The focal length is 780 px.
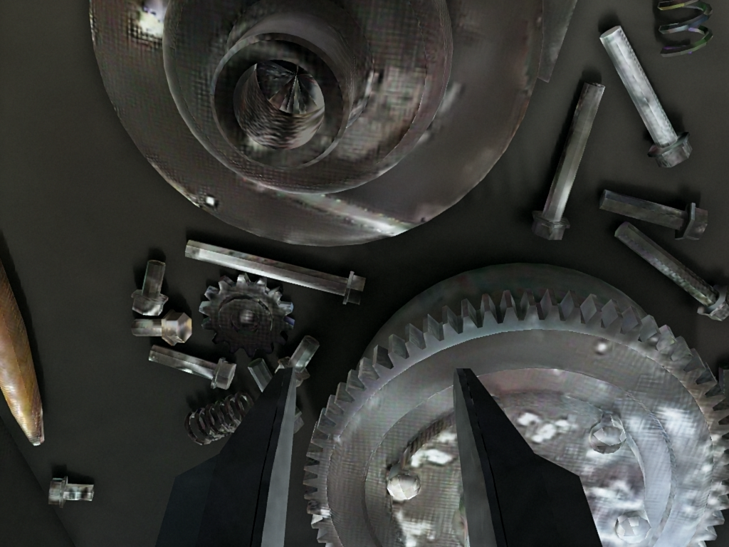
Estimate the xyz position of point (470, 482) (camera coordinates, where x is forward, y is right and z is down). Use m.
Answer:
(0.114, 0.015, 0.030)

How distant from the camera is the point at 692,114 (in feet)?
0.64

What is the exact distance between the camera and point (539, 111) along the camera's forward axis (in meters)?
0.20

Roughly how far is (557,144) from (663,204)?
0.110ft

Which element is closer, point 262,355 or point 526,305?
point 526,305

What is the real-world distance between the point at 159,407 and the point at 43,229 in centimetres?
6.8

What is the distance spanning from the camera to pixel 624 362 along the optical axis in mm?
189

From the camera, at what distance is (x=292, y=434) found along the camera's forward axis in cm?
12.9

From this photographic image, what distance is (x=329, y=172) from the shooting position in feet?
0.58

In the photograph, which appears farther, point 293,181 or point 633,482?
point 633,482

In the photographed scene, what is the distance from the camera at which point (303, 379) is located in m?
0.24

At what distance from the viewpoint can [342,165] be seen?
0.18m

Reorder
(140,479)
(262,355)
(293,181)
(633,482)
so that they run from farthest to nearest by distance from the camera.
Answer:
1. (140,479)
2. (262,355)
3. (633,482)
4. (293,181)

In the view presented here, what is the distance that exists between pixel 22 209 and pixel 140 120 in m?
0.05

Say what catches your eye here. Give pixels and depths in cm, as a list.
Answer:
- small steel spring (222,424): 24.0 cm
- smaller chain sprocket (259,318): 22.8 cm
- steel bolt (577,138): 19.5 cm

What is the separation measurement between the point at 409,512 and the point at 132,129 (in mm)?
125

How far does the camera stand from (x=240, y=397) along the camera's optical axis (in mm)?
250

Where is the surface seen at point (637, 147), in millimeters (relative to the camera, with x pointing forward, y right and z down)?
(201, 70, -32)
